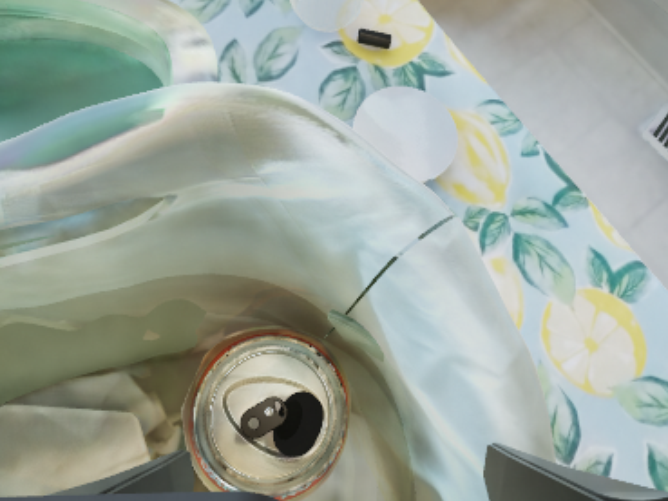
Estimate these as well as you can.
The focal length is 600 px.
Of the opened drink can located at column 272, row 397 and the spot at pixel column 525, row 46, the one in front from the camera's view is the opened drink can located at column 272, row 397.
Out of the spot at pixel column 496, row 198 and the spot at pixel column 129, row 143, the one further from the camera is the spot at pixel column 496, row 198.
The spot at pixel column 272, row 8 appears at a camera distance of 0.453 m.
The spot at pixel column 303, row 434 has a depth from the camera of 0.222 m.
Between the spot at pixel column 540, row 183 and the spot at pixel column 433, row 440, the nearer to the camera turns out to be the spot at pixel column 433, row 440.
